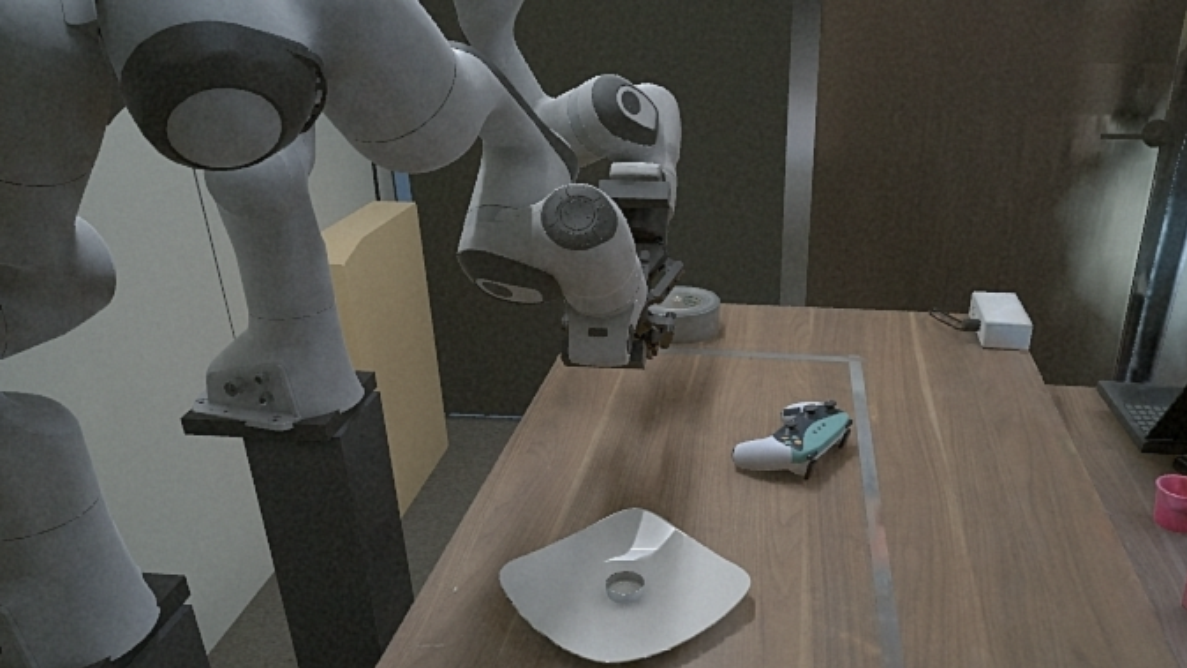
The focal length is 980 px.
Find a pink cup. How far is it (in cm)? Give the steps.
Position in the image: (1180, 512)
Opposite edges: (1169, 530), (1186, 477)
Span in pixels = sqrt((1186 - 1169)**2 + (530 - 477)**2) = 56 px
True span ~ 8.0 cm
Depth = focal length * true span / span in pixels = 980 * 8.0 / 56 = 140.0 cm
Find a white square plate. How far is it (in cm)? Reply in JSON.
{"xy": [638, 541], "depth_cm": 106.3}
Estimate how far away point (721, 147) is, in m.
2.730
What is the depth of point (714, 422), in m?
1.337
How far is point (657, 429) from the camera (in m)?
1.320
